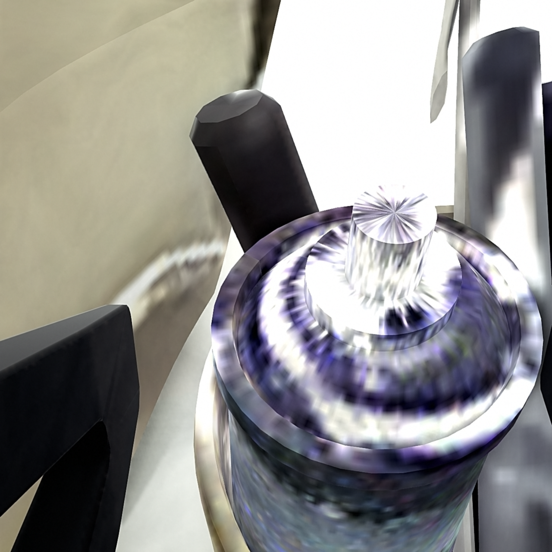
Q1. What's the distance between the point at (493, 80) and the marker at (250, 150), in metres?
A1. 0.048 meters.

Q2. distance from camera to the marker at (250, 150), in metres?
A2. 0.083 meters.

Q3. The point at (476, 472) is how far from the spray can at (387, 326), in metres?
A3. 0.026 meters.

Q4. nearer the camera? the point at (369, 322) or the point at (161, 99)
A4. The point at (369, 322).

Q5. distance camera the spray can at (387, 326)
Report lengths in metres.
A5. 0.066 meters.

